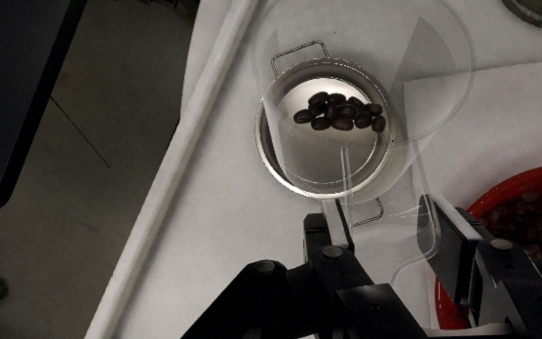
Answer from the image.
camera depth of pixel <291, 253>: 14.0 in
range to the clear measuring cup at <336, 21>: 8.3 in
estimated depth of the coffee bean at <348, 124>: 9.6 in
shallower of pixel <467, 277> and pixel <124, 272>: pixel <467, 277>
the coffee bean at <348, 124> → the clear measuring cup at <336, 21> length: 2.2 in
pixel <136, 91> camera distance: 43.6 in
